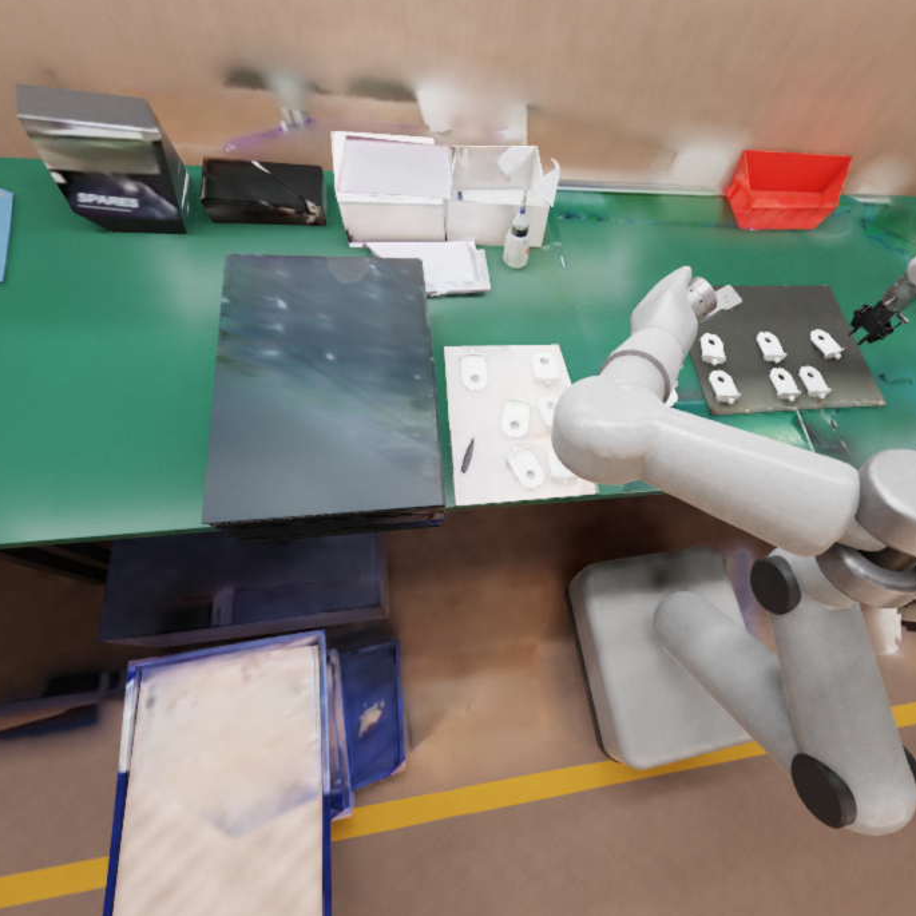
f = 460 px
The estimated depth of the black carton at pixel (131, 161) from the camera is 892 millimeters.
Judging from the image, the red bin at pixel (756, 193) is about 308 millimeters long.
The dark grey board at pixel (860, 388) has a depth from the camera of 1160 millimeters.
